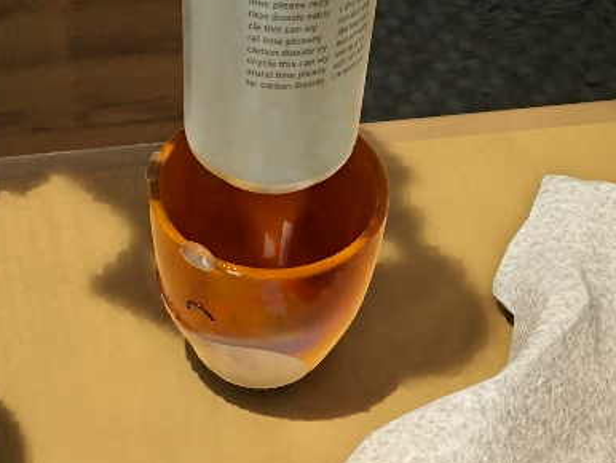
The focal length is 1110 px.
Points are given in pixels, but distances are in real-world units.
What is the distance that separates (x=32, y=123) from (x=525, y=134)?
121.0 cm

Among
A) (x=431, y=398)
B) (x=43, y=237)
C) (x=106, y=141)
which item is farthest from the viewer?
(x=106, y=141)

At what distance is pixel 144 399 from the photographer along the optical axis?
1.455 feet

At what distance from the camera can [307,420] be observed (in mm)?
443

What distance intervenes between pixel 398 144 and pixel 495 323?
113 mm

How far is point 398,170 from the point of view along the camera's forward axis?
0.540 metres

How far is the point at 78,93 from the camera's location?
1700 mm

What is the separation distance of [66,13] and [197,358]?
4.827 ft

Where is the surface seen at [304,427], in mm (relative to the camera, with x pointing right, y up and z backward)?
(-2, -78, -441)

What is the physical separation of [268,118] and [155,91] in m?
1.410

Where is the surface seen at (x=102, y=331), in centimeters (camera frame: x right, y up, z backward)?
(-8.6, -4.2, -46.4)

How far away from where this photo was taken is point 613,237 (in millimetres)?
492

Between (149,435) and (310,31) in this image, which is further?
(149,435)

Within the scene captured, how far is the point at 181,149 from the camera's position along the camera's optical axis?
0.414m

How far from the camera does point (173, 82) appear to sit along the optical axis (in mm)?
1732

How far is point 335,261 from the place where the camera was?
0.377 metres

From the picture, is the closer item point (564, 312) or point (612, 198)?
point (564, 312)
